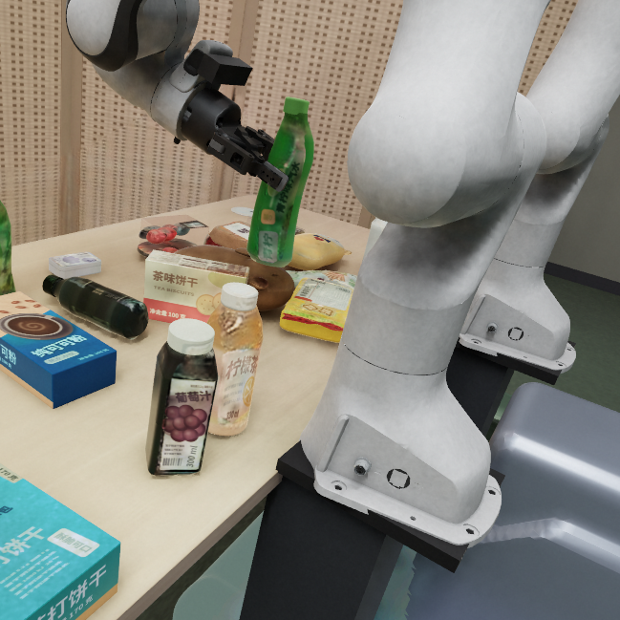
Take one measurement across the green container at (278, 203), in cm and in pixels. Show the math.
True span: about 19.5 cm
Edges: (266, 265), (298, 113)
Span in pixels = sqrt((298 - 266)^2 + (265 - 113)^2) = 155 px
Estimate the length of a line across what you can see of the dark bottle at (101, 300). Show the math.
True span: about 5.5 cm
Edges: (92, 322), (107, 287)
Span in pixels = sqrt((107 - 92)^2 + (322 - 287)^2) = 38 px
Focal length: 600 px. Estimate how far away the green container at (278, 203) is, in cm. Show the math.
Depth = focal length * true span / span in pixels = 600 * 19.5 / 155 = 75.5 cm
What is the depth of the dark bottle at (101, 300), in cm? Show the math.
Depth = focal length * true span / span in pixels = 600 * 5.5 / 38 = 86.8 cm
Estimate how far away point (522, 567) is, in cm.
75.0
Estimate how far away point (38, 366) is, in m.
0.67
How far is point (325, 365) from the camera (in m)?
0.87
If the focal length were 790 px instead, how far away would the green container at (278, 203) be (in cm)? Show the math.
Depth = focal length * true span / span in pixels = 790 * 19.5 / 155 = 99.4 cm
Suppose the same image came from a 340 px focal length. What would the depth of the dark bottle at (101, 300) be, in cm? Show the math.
Depth = focal length * true span / span in pixels = 340 * 5.5 / 38 = 49.2 cm
